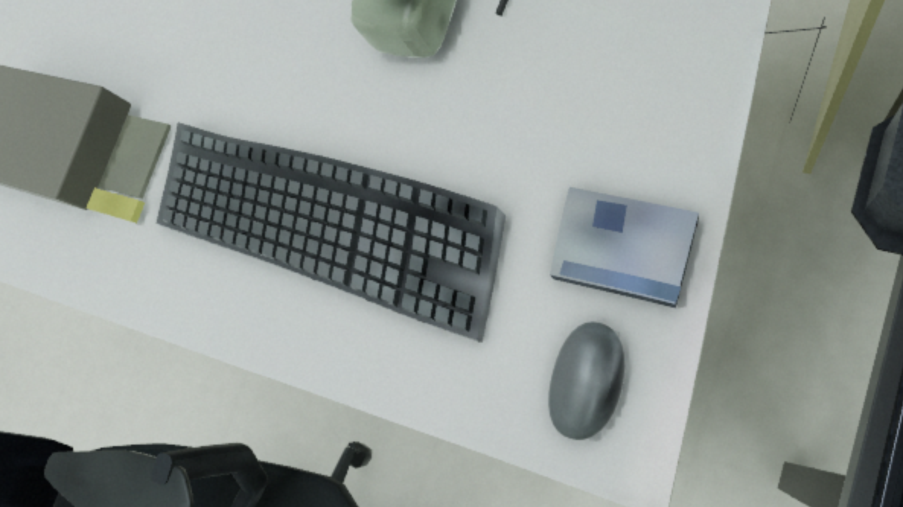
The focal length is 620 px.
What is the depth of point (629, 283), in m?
0.507
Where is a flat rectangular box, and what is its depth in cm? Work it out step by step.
Position in the image: (602, 232)
Edge pixels: (558, 230), (687, 260)
Span in the image = sqrt((687 - 558)^2 + (260 - 230)^2) = 132 px
Physical span: about 11.0 cm
Depth = focal length * physical span / span in the image = 620 * 11.0 / 132 = 51.7 cm
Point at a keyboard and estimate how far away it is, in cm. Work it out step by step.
Position in the image: (422, 239)
Edge pixels: (313, 280), (352, 164)
Span in the image = sqrt((352 - 313)^2 + (280 - 164)^2) = 122 px
Physical span: about 11.5 cm
Depth = focal length * physical span / span in the image = 620 * 11.5 / 122 = 58.4 cm
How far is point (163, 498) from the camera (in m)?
0.633
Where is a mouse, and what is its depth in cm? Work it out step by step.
Position in the image: (583, 413)
Edge pixels: (572, 439), (602, 322)
Span in the image = sqrt((602 - 572)^2 + (439 - 322)^2) = 121 px
Physical span: about 9.6 cm
Depth = focal length * physical span / span in the image = 620 * 9.6 / 121 = 49.2 cm
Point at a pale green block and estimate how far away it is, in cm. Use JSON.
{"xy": [410, 25], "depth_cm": 56.9}
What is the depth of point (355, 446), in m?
1.251
